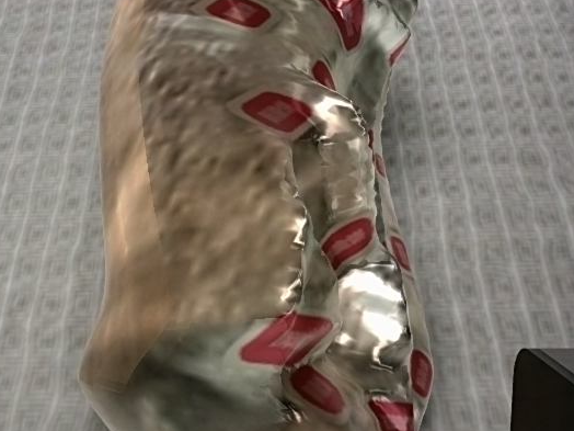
Give the range difference of point (56, 57) relative to point (161, 313). [millimetres] Number only.

135

How far is the shiny gold-brown food package near (270, 347) from me, looking through this camera (millimetres)? Number only.

131

Next, the distance between the shiny gold-brown food package near (270, 347) and point (276, 61). [millimetres] Number only.

68

Which of point (276, 61) and point (47, 161) is at the greater distance from the camera?

point (47, 161)

